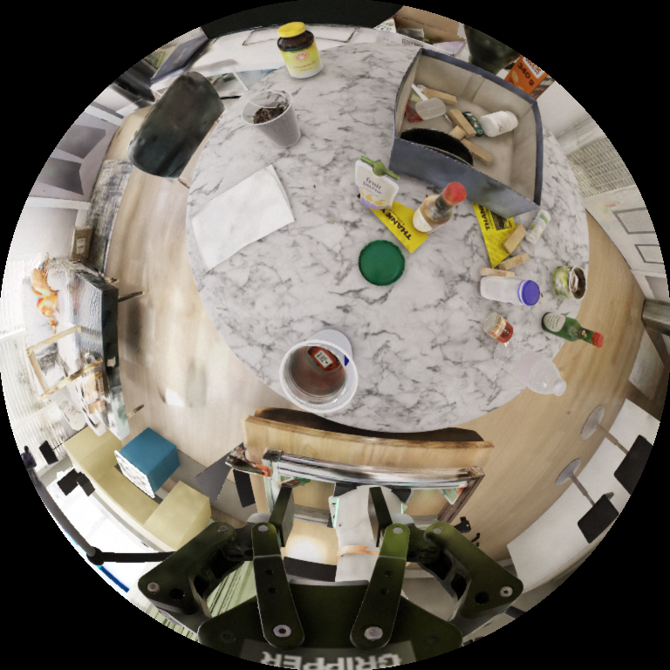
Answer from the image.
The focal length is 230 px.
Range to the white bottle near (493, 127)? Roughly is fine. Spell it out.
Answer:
ten inches
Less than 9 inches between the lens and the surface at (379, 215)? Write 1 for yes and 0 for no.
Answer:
0
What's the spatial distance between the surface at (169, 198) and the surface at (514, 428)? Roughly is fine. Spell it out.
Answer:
one hundred sixteen inches
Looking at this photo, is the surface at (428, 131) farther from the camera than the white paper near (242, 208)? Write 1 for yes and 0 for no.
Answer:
0
